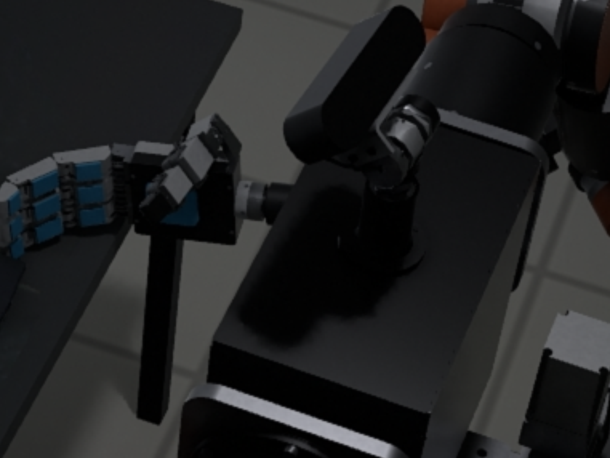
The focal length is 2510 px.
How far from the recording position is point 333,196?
205.7 centimetres

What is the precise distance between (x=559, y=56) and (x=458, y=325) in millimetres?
446

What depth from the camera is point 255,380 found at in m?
1.952

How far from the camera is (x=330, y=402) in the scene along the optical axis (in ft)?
6.359

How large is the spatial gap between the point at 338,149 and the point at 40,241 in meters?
0.895

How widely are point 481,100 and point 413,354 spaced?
35.5 centimetres

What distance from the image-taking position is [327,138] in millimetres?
1857

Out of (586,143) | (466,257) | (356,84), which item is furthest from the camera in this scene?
(586,143)

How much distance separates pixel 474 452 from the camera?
2.246m

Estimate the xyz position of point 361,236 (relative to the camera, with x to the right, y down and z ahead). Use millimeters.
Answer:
(45, 6, 2003)

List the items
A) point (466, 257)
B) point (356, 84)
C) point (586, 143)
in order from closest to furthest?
point (356, 84) → point (466, 257) → point (586, 143)

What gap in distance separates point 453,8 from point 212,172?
0.391 m

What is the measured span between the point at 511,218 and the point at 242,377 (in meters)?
0.272

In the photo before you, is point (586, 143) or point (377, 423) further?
point (586, 143)

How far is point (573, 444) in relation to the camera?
206.1 centimetres

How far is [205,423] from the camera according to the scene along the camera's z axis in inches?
76.56

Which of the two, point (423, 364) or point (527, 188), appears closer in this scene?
point (423, 364)

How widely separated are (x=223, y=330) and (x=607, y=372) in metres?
0.312

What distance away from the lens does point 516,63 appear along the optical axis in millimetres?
2268

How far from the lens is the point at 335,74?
189.7 cm

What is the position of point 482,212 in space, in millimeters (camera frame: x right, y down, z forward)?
(146, -14, 2061)

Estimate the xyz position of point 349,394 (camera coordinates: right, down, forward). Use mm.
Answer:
(34, 127, 1924)

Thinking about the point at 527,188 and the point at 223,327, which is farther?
the point at 527,188
